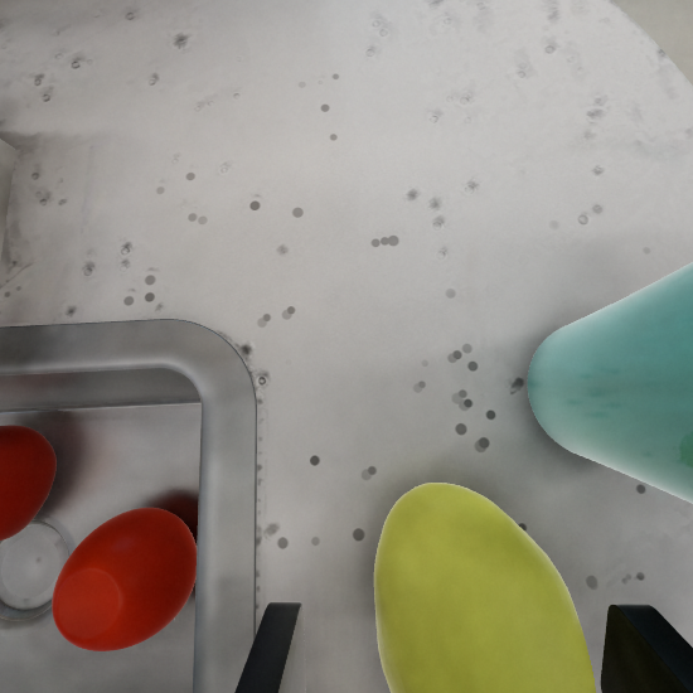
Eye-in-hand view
<question>Does the red ball at 136,580 lie on the left-hand or right-hand side of the gripper?
1. left 2. right</question>
<answer>1</answer>
<question>How much up or down, in tool terms, separates the jaws' aim from the surface at 161,430?</question>
<answer>up: 8 mm</answer>
<question>To get my fingers lined up with the surface at 96,455, which way and how far do I move sideways?
1. left: 146 mm 2. right: 146 mm</question>
<answer>1</answer>
<question>Before grasping the surface at 161,430, does the gripper need to go left?
1. Yes 2. No</question>
<answer>1</answer>
<question>how far do the fingers have to go forward to get to the red ball at 136,580
1. 44 mm 2. 29 mm 3. 19 mm</question>
<answer>1</answer>
